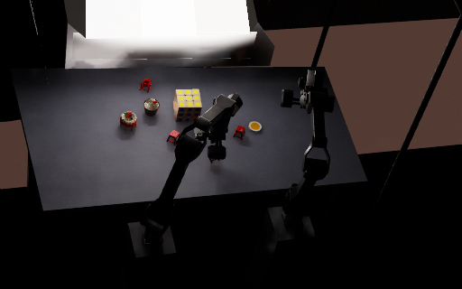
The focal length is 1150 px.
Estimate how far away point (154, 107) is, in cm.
417.3
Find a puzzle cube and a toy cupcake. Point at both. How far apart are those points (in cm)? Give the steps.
Puzzle cube: at (187, 113), depth ~ 417.7 cm
Toy cupcake: at (149, 108), depth ~ 417.0 cm
Offset in the image plane ~ 13.9 cm
Depth offset = 417.7 - 417.0 = 0.7 cm
Total distance = sqrt(offset in the image plane**2 + depth offset**2) = sqrt(13.9**2 + 0.7**2) = 13.9 cm
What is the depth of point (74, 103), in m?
4.188
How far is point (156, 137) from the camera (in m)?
4.151
